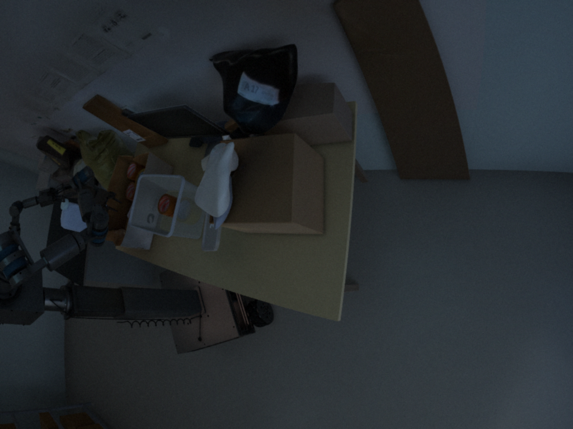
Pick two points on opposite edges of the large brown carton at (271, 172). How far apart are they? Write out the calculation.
Real size ≈ 33.2 cm
Edge pixels: (271, 134), (271, 233)
Size in pixels = 233 - 134 = 99 px
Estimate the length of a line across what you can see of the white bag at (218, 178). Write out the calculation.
Real size ≈ 23.3 cm
Edge pixels: (207, 213), (231, 141)
Size in pixels = sqrt((231 - 207)^2 + (213 - 141)^2) = 76 px
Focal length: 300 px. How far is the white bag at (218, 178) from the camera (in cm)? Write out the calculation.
Depth = focal length * real size / size in pixels = 300 * 23.3 / 76 = 92.0 cm
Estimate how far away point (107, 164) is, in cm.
156.2
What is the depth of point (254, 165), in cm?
92.5
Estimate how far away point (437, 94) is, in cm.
83.9
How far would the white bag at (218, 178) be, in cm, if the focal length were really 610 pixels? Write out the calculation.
Depth = focal length * real size / size in pixels = 610 * 23.3 / 76 = 187.0 cm
